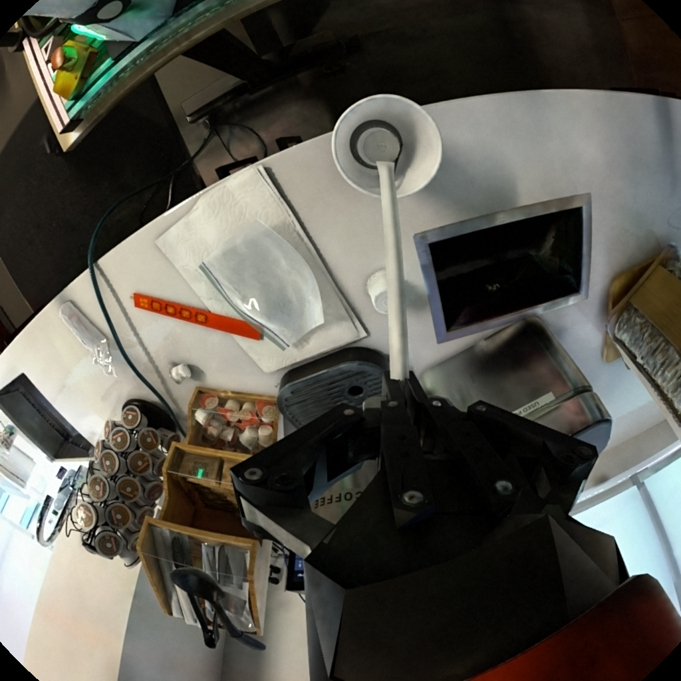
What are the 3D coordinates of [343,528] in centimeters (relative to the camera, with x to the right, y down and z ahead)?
(0.1, 4.7, 6.9)

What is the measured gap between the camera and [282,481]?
0.263ft

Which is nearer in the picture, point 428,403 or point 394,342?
point 428,403

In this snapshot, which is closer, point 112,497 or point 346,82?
point 112,497

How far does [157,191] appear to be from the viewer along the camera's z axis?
107.9cm

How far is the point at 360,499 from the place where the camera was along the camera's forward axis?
0.079 meters

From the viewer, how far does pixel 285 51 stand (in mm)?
705

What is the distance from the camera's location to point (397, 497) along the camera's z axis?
0.069 meters

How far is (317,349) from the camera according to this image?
0.480 m

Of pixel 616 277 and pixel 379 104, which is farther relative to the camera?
pixel 616 277

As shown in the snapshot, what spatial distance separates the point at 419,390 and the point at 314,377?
334 mm

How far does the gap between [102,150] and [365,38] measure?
1.186 m

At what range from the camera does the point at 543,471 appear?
0.290 ft

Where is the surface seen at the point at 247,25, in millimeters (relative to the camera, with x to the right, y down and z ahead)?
(-343, -1164, 700)

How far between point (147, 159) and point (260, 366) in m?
1.154

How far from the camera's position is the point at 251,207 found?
35.3 centimetres

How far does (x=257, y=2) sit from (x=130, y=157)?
109.4cm
